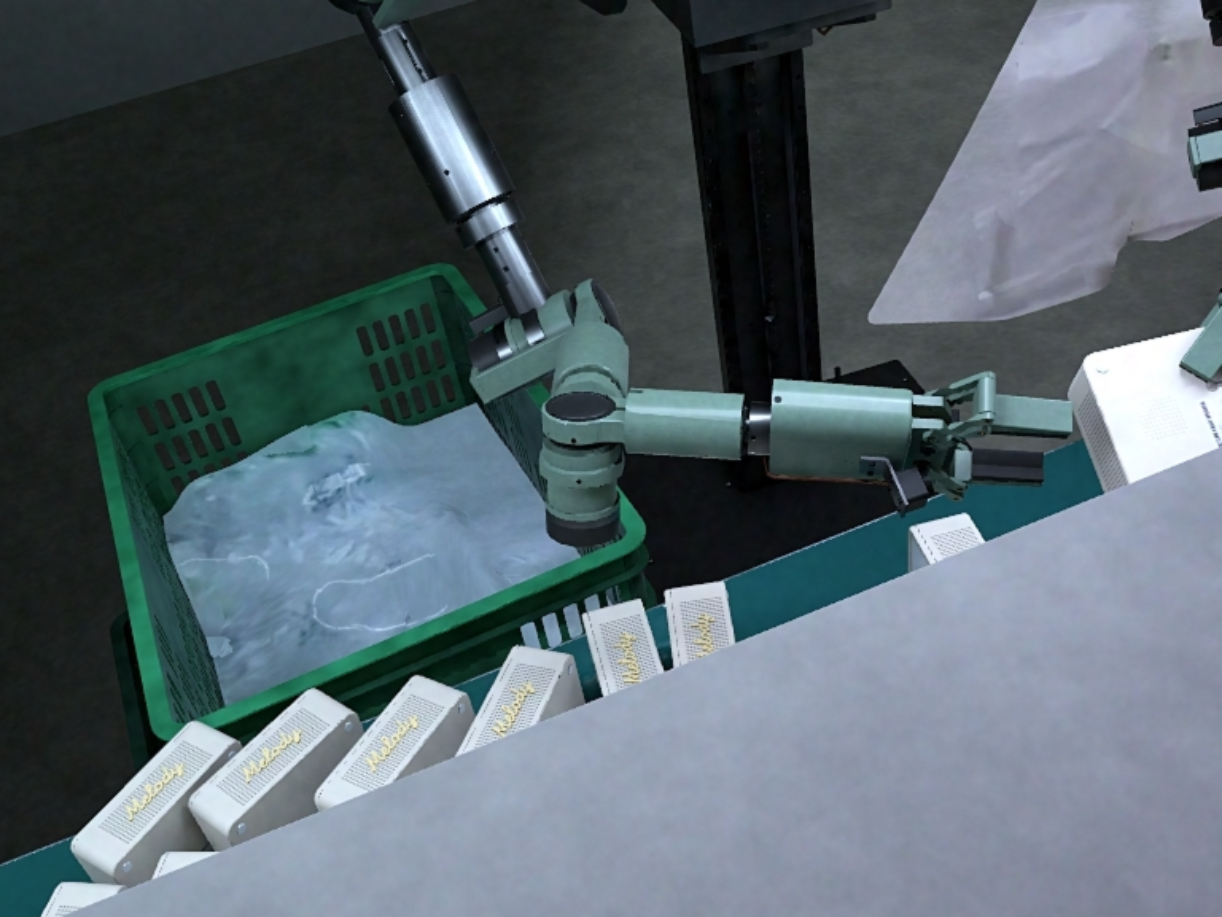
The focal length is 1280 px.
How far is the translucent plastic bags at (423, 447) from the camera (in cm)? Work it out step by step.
Actual span ≈ 22.1 cm
Edges: (339, 474), (491, 426)
Apparent span = √((491 − 339)² + (474 − 426)²) = 159 px
Depth = focal length × actual span / apparent span = 1280 × 22.1 / 159 = 177.9 cm
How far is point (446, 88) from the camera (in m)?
1.16
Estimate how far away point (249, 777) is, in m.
1.02
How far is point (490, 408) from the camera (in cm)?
176.6
